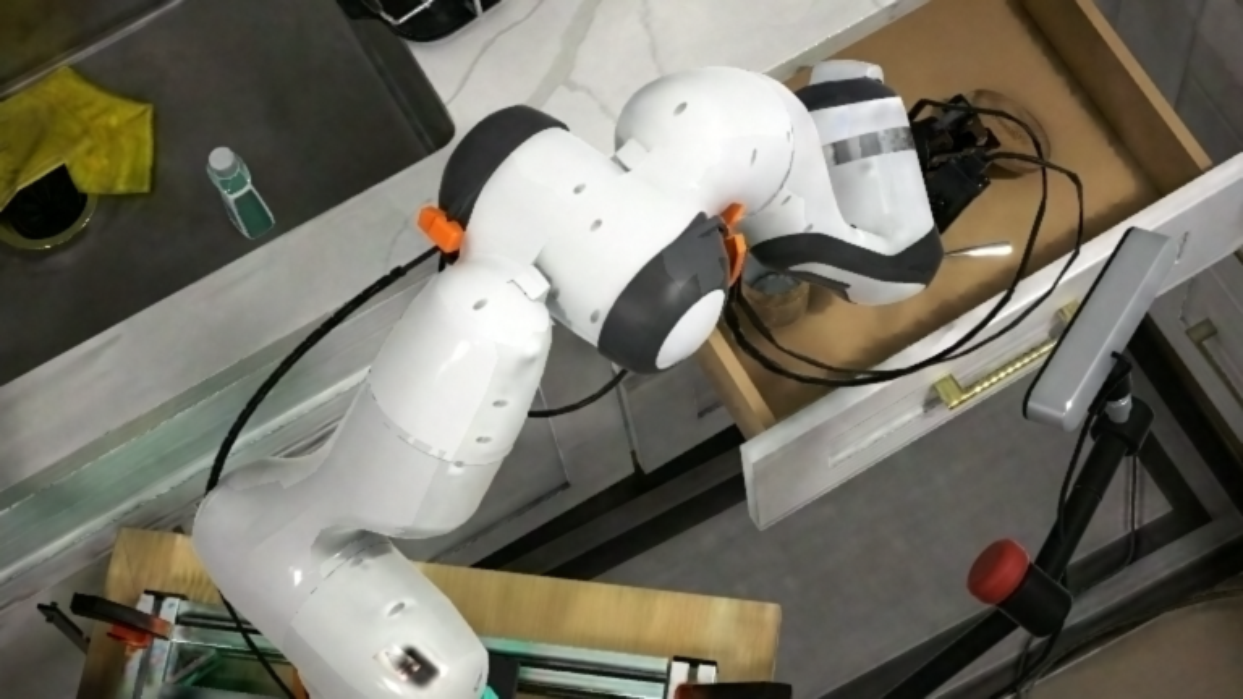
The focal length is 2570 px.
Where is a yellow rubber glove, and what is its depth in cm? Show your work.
Pixel: (47, 110)
Edge pixels: (76, 71), (76, 189)
Span in the image = 189 - 71 = 118 px
Real span ≈ 12.1 cm
Distance from the camera = focal length × real span / span in the image = 2570 × 12.1 / 118 = 263.5 cm
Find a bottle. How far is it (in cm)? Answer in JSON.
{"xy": [258, 222], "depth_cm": 242.6}
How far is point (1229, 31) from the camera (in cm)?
231.6
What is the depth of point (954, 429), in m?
3.053
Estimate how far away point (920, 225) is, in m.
2.038
